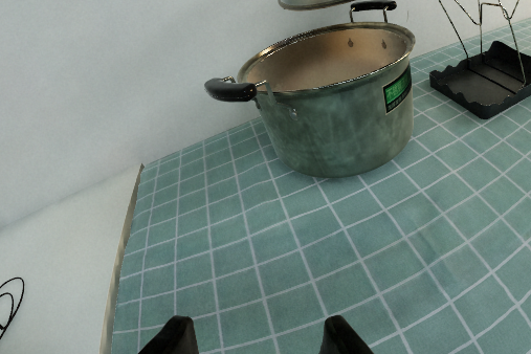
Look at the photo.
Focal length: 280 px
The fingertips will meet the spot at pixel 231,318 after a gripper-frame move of 0.027m to the left, 0.116m down and 0.134m forward.
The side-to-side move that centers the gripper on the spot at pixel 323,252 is 0.058m to the right.
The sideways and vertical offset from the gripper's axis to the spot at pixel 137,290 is 0.146m to the left and 0.135m down.
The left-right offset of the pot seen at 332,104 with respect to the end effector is 0.067m to the right.
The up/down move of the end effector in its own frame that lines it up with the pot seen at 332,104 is 0.076m up.
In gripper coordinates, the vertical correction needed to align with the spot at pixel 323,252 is 0.064m down.
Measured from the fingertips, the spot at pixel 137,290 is 0.272m away.
